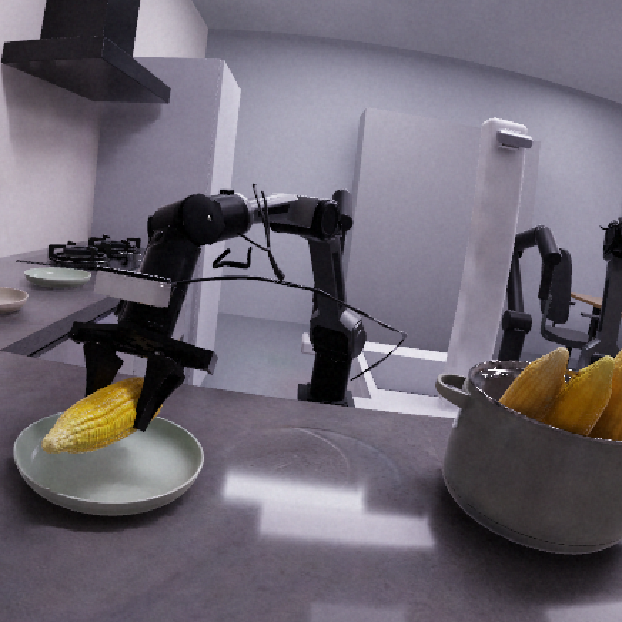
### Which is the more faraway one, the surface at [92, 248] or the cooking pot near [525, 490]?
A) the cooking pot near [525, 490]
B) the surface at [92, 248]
B

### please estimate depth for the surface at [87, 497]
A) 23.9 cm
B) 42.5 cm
B

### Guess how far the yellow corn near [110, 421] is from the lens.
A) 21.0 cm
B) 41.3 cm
B

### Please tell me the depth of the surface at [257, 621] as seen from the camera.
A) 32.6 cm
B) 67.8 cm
A

